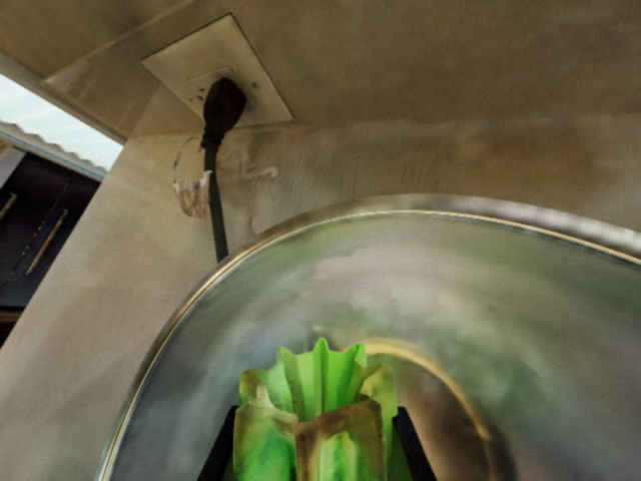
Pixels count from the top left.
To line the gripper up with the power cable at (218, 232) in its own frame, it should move 7.5 cm left and 6.4 cm up.
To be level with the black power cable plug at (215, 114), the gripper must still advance 11.0 cm.
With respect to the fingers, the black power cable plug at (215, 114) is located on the left.
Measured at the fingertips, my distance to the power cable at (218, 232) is 12.8 cm.
